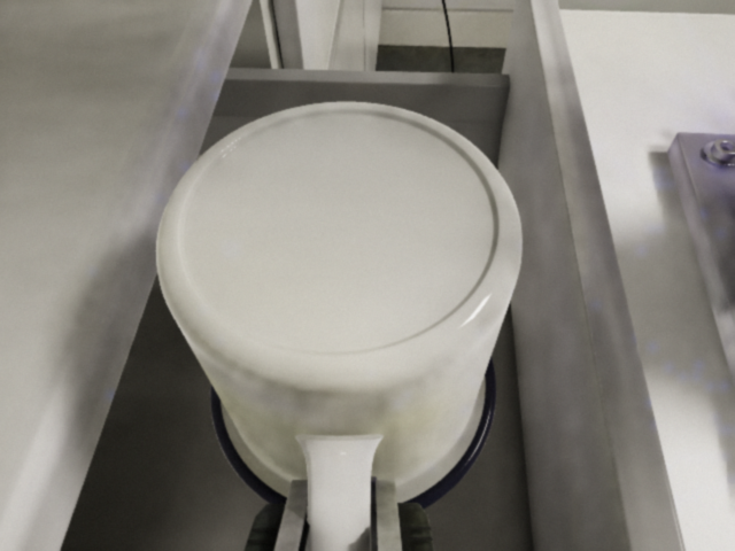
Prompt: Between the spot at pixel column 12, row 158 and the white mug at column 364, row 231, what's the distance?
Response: 14.6 centimetres

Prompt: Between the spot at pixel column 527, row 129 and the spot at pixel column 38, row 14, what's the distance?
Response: 26.6 centimetres

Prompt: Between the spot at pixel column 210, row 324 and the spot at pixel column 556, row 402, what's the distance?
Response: 20.6 centimetres

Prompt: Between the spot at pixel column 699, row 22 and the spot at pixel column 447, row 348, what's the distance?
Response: 52.6 centimetres

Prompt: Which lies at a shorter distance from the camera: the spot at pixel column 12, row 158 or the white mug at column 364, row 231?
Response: the white mug at column 364, row 231

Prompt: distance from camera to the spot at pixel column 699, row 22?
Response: 49.5 centimetres

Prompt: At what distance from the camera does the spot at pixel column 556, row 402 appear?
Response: 27.0 centimetres

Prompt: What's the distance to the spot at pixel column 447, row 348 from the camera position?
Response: 10.6 centimetres

